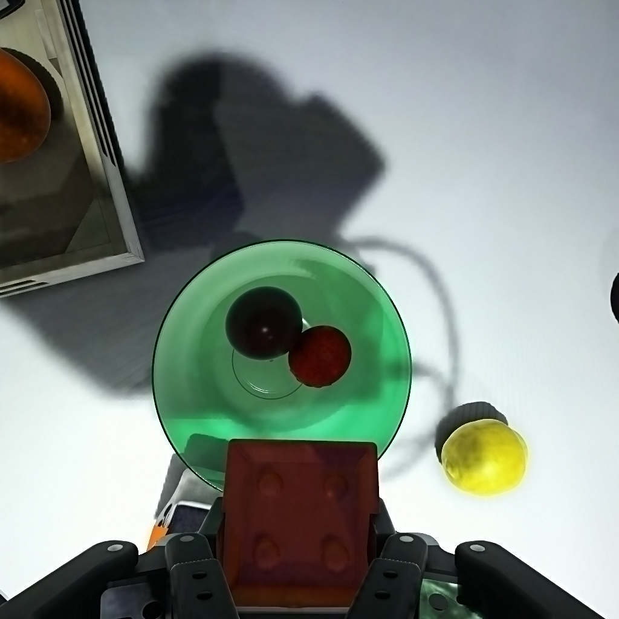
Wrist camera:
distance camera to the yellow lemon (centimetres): 33.0
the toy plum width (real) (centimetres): 5.1
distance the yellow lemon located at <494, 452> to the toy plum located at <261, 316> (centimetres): 18.4
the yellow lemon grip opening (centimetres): 6.1
